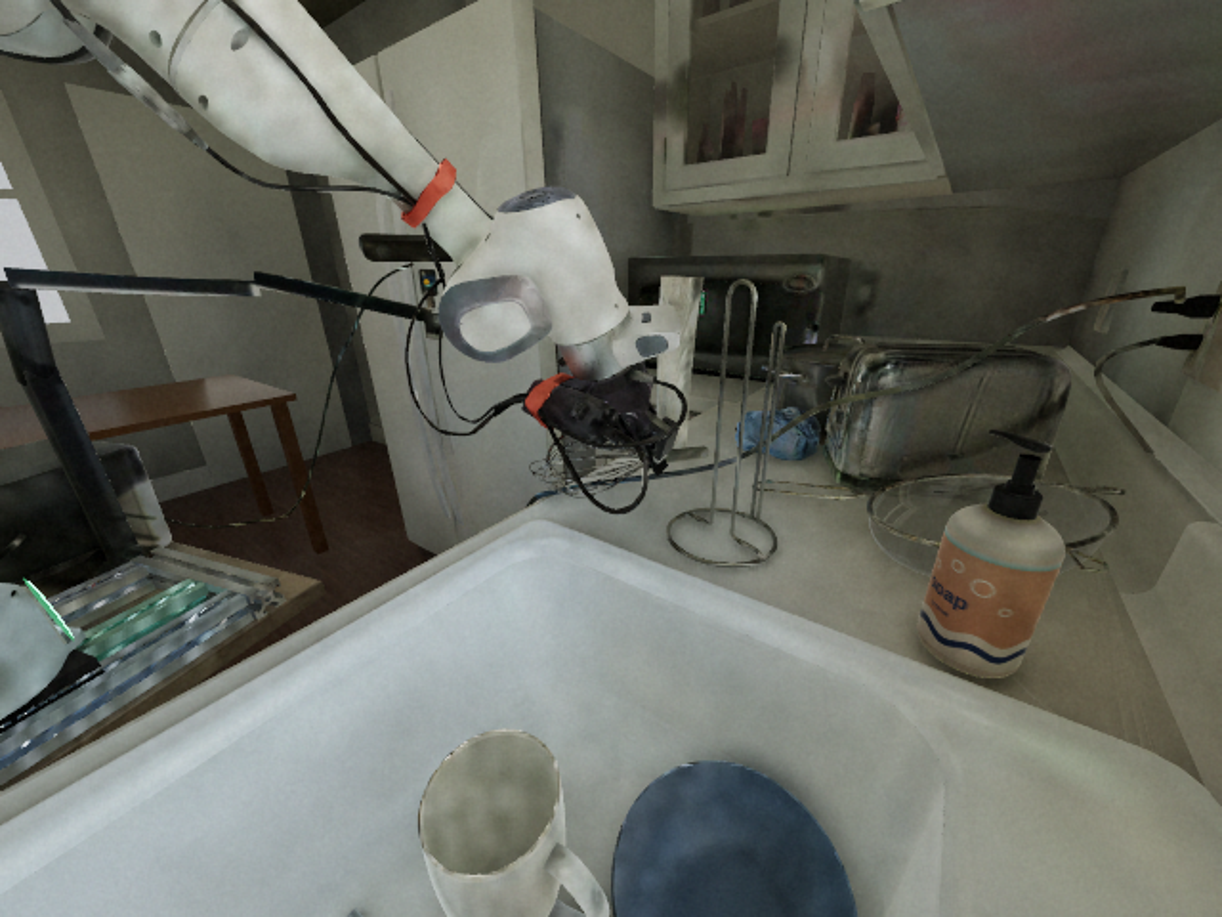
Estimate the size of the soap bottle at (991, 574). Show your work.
True span ≈ 16.6 cm
Opposite edges: (952, 668), (1040, 457)
Apparent span = sqrt((1040 - 952)^2 + (668 - 457)^2) = 229 px
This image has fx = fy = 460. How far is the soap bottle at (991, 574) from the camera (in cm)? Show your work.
Distance from the camera = focal length * true span / apparent span = 460 * 16.6 / 229 = 33.3 cm
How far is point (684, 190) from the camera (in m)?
1.289
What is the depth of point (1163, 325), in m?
0.644
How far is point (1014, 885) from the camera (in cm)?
22.5
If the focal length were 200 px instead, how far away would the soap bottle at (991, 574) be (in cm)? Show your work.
Distance from the camera = focal length * true span / apparent span = 200 * 16.6 / 229 = 14.5 cm
